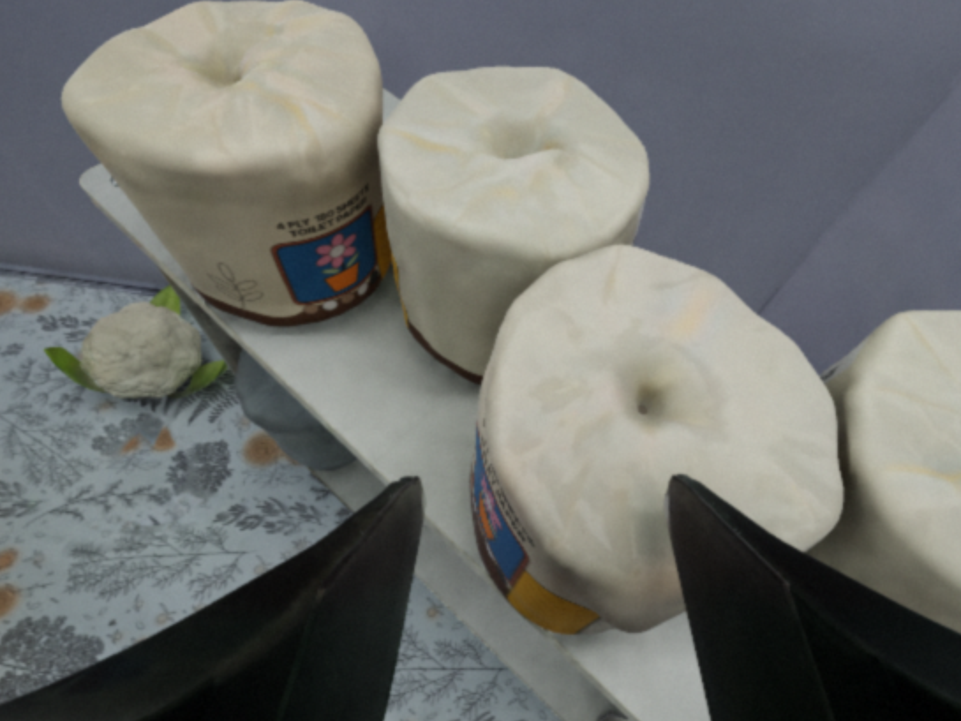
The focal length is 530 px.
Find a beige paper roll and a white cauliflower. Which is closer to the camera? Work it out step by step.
Beige paper roll: pixel (302, 237), depth ≈ 23.2 cm
White cauliflower: pixel (145, 344), depth ≈ 56.8 cm
Depths: 23.2 < 56.8
Closer to the camera: beige paper roll
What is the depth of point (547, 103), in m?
0.23
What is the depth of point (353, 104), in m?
0.21
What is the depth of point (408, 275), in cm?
23.7
